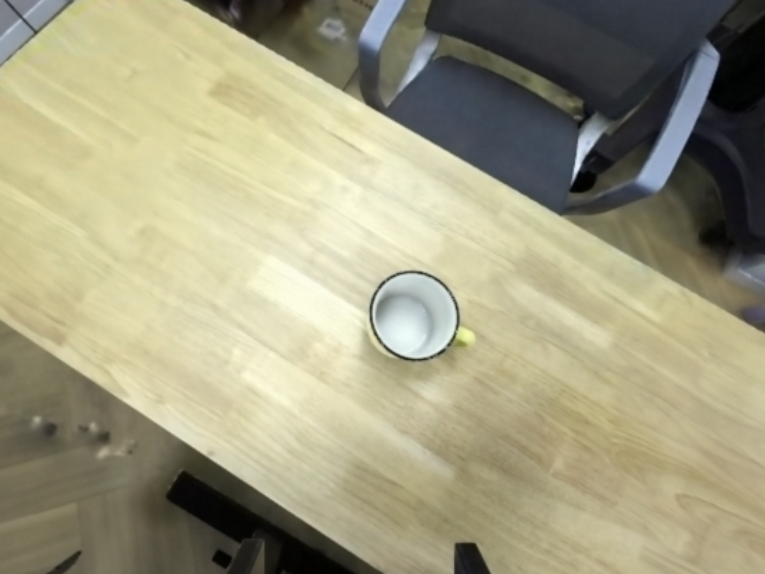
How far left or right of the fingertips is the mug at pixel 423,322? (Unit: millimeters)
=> 87 mm to the right.
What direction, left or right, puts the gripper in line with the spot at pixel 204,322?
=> Left.
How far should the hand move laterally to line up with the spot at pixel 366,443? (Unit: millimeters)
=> 13 mm to the right.
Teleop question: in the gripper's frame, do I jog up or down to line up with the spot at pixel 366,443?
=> Down.
